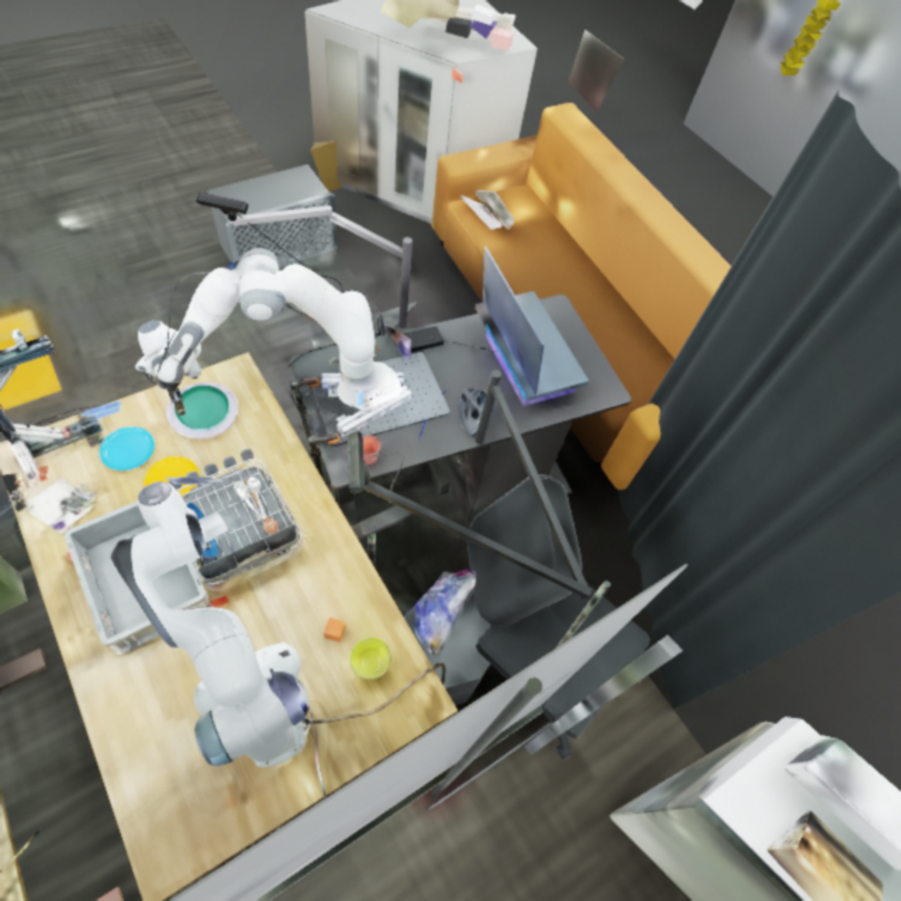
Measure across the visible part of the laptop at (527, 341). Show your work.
Actual size ~ 53.2 cm
Edge pixels: (484, 269), (558, 392)
Apparent size = sqrt((558 - 484)**2 + (392 - 269)**2) = 144 px
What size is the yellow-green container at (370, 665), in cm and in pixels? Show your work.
Actual size ~ 12.3 cm
Edge pixels: (349, 658), (391, 658)
Apparent size = 391 - 349 = 42 px
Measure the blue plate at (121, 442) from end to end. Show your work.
Actual size ~ 17.8 cm
Edge pixels: (100, 448), (154, 448)
Apparent size = 154 - 100 = 54 px
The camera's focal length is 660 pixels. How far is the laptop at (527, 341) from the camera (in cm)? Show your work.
Distance = focal length * actual size / apparent size = 660 * 53.2 / 144 = 243.8 cm
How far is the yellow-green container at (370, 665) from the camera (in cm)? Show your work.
Distance = focal length * actual size / apparent size = 660 * 12.3 / 42 = 193.3 cm
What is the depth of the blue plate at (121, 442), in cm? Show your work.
Distance = focal length * actual size / apparent size = 660 * 17.8 / 54 = 217.6 cm
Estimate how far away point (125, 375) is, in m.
3.310
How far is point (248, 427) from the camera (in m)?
2.383
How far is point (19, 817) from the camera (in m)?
2.294
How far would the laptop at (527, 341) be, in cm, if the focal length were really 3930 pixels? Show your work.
Distance = focal length * actual size / apparent size = 3930 * 53.2 / 144 = 1451.9 cm
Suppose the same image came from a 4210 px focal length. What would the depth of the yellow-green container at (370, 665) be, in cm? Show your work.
Distance = focal length * actual size / apparent size = 4210 * 12.3 / 42 = 1232.9 cm
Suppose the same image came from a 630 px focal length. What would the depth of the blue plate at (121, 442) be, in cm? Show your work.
Distance = focal length * actual size / apparent size = 630 * 17.8 / 54 = 207.7 cm
